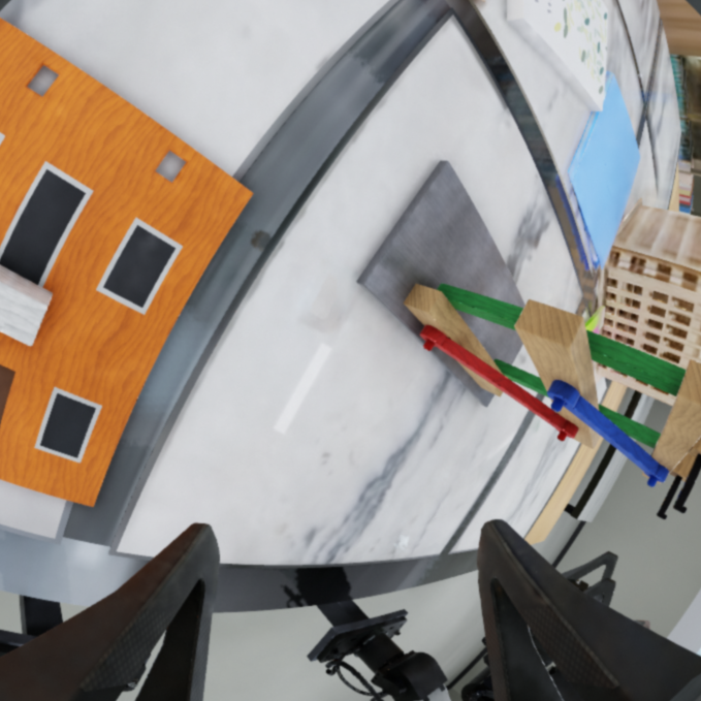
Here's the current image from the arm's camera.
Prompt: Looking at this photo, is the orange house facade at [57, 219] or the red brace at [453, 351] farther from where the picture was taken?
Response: the red brace

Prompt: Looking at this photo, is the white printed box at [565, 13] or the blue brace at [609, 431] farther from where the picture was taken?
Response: the white printed box

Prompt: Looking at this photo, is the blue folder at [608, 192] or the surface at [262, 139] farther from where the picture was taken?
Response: the blue folder at [608, 192]

